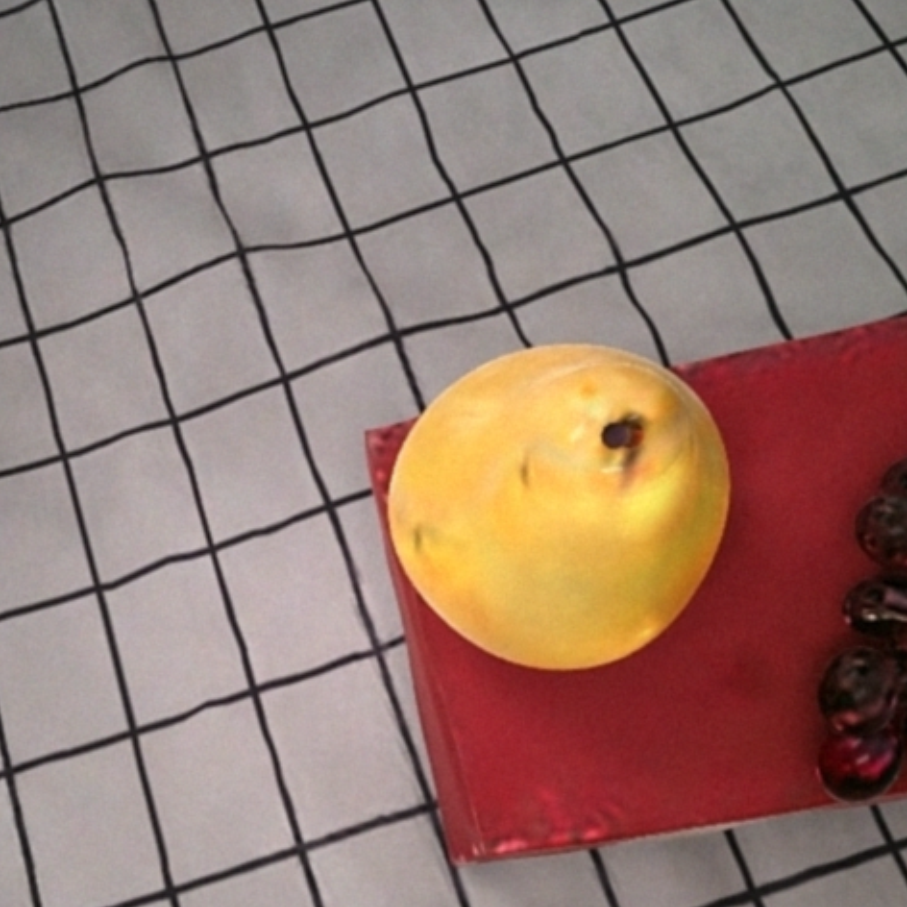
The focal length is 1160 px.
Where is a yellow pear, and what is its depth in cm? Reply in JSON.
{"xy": [573, 506], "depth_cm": 21.1}
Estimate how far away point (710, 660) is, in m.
0.284
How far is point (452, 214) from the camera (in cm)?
38.9
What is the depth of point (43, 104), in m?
0.427
